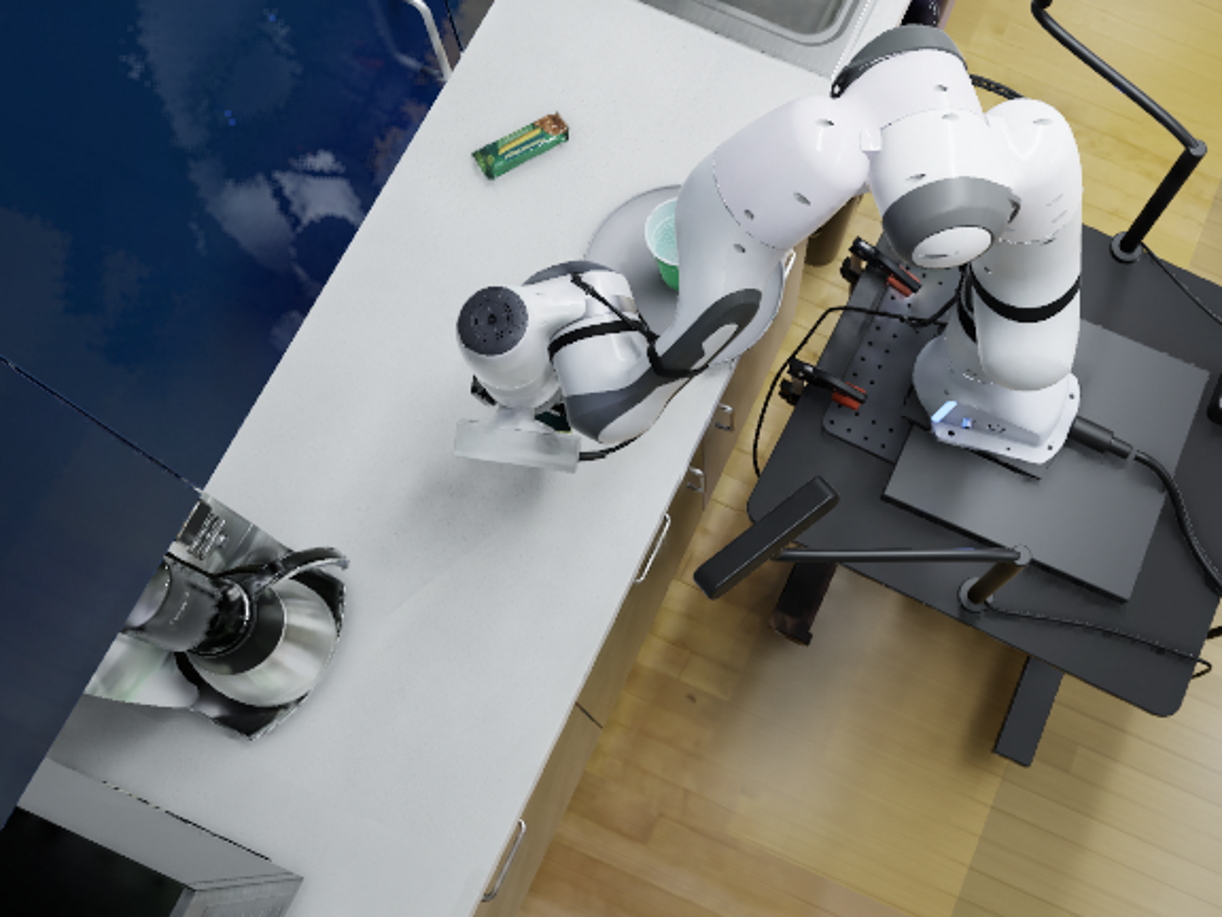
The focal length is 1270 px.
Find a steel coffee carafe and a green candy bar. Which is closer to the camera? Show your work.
Steel coffee carafe: pixel (308, 637), depth ≈ 143.1 cm
Green candy bar: pixel (510, 151), depth ≈ 169.5 cm
Depths: 143.1 < 169.5
Answer: steel coffee carafe
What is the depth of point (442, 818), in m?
1.48
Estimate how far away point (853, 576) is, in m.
2.45
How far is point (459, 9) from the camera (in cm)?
107.3
